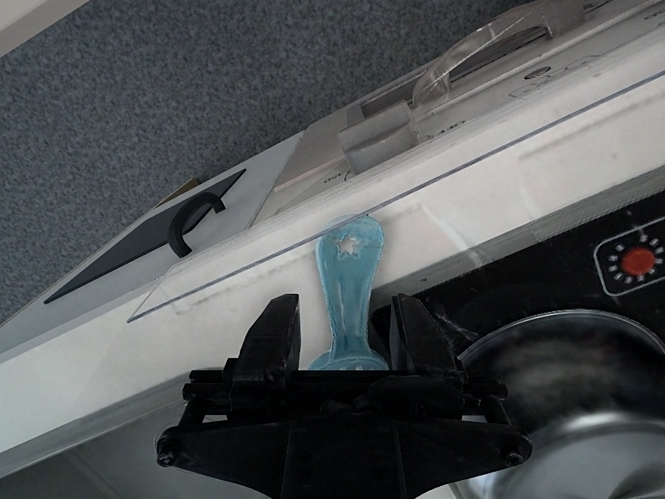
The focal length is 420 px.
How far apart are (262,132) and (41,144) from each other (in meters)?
0.421

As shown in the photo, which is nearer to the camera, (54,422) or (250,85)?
(54,422)

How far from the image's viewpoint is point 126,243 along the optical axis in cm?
42.5

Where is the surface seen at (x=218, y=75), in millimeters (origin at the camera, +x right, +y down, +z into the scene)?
(-201, -307, 753)

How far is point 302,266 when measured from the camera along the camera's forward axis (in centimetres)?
18.6

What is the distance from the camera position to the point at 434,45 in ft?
2.365

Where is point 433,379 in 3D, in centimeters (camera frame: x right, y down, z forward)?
(2.8, 3.6, 11.6)

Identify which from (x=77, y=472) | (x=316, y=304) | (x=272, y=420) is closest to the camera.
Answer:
(x=272, y=420)

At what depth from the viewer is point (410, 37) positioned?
2.354 ft

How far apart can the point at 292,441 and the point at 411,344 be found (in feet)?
0.161

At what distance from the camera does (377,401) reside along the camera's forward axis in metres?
0.116

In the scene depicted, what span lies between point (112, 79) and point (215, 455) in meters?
0.821

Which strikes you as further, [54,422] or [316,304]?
[54,422]

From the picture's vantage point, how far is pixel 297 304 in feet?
0.530

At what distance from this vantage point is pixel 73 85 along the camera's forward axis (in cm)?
76.8

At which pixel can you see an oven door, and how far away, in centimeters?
[539, 42], 28.8 centimeters

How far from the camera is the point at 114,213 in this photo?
86.6cm

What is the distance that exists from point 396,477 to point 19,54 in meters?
0.946
